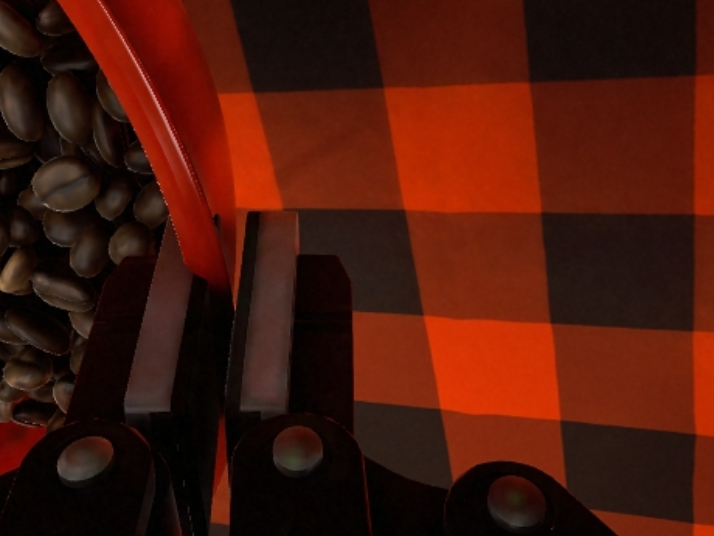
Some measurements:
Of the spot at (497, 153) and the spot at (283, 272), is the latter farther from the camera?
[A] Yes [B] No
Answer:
B
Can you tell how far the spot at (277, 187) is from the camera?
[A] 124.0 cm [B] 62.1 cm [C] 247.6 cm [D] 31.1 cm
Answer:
D
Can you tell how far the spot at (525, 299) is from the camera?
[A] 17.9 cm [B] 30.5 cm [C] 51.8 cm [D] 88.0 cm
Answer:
B
